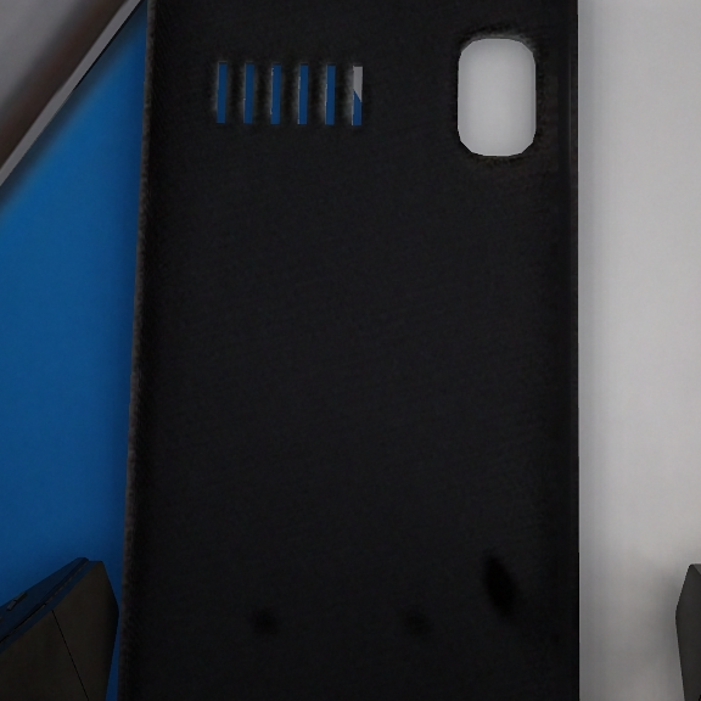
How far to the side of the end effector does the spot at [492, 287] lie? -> right by 1.1 cm
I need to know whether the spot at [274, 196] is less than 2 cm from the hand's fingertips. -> no
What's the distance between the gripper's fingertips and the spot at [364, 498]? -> 1.2 cm
